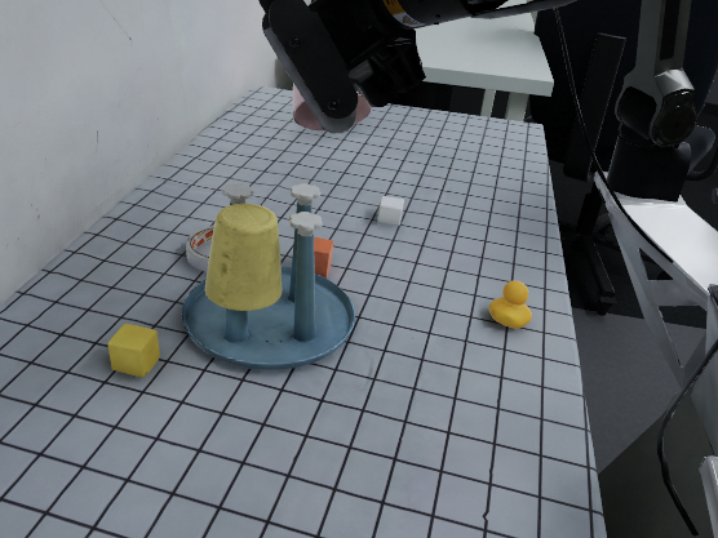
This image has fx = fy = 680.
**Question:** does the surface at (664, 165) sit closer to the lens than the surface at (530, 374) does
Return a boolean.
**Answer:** False

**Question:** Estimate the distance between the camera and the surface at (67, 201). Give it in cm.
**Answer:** 80.2 cm

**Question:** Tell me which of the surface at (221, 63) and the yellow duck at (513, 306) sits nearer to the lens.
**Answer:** The yellow duck at (513, 306)

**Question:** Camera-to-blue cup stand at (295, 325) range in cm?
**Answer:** 69.1 cm

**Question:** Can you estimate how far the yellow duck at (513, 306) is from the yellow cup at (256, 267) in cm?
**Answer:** 29.5 cm

